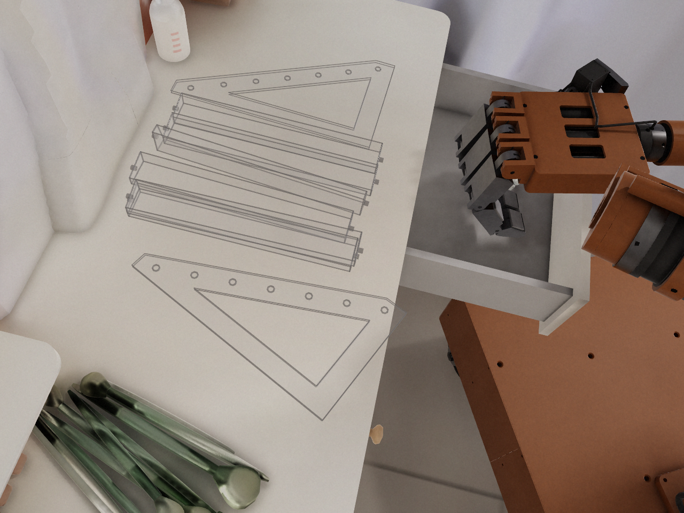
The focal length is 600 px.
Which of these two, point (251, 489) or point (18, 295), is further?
point (18, 295)

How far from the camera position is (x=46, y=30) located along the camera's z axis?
0.48m

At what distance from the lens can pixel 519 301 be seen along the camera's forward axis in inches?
29.02

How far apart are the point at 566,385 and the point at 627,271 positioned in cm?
63.1

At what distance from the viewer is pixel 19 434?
44.0 cm

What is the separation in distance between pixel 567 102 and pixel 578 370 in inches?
22.93

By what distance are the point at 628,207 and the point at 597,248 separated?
0.137 ft

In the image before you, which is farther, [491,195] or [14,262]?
[491,195]

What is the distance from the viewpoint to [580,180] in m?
0.63

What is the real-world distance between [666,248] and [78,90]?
1.740 feet

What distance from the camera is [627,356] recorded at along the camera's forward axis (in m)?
1.10

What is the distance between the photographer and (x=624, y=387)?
1.07 meters

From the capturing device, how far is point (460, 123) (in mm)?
904

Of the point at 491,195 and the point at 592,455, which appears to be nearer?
the point at 491,195

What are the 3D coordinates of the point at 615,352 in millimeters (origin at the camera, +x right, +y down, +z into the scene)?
(506, 178, 1101)

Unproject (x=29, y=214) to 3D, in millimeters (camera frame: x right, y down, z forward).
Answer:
(-300, -41, 571)

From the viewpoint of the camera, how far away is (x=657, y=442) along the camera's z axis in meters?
1.03
